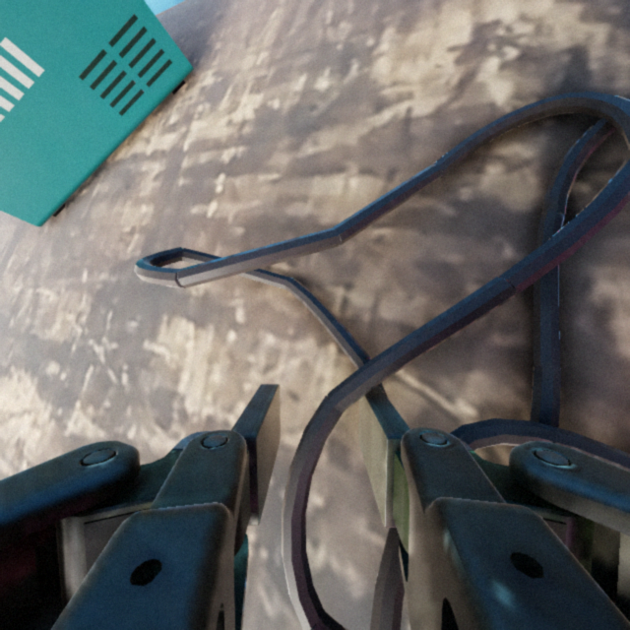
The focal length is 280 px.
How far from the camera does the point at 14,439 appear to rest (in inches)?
8.48

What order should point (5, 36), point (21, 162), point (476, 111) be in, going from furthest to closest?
point (21, 162), point (5, 36), point (476, 111)

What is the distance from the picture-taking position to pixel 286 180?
178 mm

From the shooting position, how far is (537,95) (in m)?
0.130

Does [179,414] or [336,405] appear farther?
[179,414]

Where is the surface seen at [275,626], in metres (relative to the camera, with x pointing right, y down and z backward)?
(-0.016, 0.124, -0.111)

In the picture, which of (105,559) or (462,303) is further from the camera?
(462,303)

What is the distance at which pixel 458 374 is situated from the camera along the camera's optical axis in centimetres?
11.1

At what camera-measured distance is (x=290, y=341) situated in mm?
144

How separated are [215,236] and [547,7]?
0.217 meters

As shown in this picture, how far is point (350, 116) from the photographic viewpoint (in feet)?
0.565

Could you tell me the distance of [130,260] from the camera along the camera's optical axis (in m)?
0.222

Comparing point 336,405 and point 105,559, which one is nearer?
point 105,559

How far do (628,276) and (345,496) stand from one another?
5.23 inches

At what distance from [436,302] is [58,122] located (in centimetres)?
33.7

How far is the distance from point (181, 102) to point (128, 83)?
0.137 ft

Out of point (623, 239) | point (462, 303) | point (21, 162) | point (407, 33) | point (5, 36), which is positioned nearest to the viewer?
point (462, 303)

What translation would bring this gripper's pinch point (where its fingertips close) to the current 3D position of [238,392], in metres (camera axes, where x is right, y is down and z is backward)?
(-0.042, 0.006, -0.048)

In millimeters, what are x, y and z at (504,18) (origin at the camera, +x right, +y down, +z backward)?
(101, -158, -149)

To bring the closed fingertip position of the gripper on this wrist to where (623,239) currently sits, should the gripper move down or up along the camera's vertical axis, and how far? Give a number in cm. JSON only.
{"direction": "up", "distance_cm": 6.2}

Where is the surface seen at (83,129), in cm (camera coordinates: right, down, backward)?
(-20.8, -16.6, -25.0)

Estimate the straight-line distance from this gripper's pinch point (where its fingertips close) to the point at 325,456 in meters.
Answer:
0.034

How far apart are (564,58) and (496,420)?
0.169 meters

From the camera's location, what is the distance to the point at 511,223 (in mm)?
119

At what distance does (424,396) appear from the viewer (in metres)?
0.113

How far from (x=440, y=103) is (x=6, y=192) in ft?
1.203

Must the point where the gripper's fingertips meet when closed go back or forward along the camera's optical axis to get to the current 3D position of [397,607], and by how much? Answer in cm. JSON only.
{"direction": "back", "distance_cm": 3.3}
